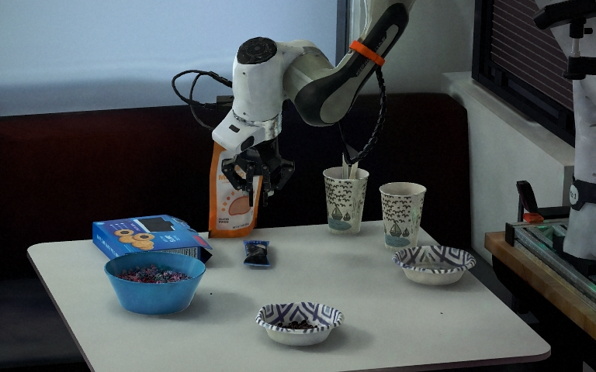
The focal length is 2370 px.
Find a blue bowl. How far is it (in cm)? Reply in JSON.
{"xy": [161, 299], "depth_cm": 404.6}
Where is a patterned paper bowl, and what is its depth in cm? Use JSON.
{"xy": [431, 258], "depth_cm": 434.2}
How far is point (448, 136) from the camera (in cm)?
522.2
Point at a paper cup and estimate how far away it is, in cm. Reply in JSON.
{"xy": [400, 220], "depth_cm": 440.5}
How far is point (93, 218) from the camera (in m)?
5.01
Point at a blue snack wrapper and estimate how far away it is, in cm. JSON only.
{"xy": [257, 250], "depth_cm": 437.2}
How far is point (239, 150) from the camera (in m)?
4.18
